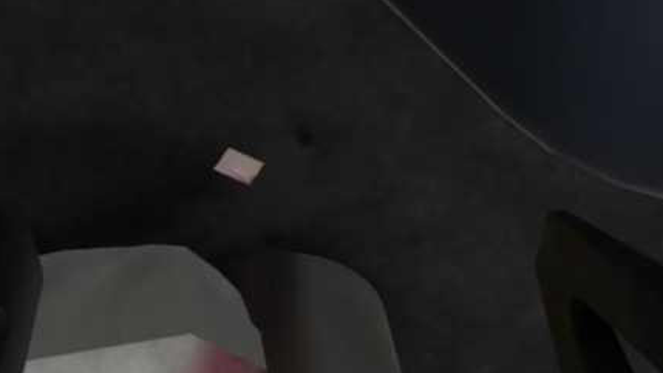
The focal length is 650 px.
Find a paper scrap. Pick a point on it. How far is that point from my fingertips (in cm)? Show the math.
Where the fingertips would meet: at (287, 241), depth ≈ 11.6 cm
Paper scrap: at (244, 164), depth ≈ 72.6 cm
Ahead = object depth − fingertip depth = 72.6 − 11.6 = 61.0 cm
Right of the fingertips ≈ -5.0 cm
Down from the fingertips ≈ 2.5 cm
Total distance = √(ahead² + right² + down²) = √(61.0² + (-5.0)² + 2.5²) = 61.3 cm
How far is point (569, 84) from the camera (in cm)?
22.3
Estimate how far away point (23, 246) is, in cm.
11.1
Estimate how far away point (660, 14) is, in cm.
20.9
